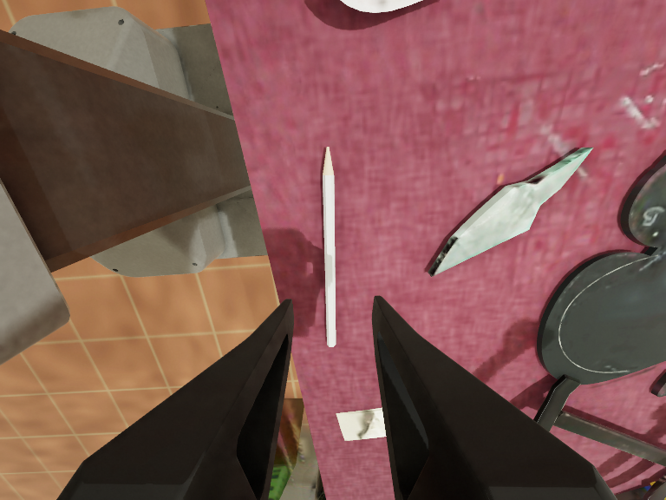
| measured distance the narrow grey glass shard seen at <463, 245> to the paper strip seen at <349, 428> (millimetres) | 175 |
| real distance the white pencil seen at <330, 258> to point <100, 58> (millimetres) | 521 |
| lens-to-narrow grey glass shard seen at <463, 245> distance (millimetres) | 144 |
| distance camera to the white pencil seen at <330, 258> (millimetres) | 149 |
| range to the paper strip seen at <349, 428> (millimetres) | 208 |
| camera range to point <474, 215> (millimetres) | 142 |
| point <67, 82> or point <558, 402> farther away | point <558, 402> |
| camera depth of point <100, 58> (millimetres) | 384 |
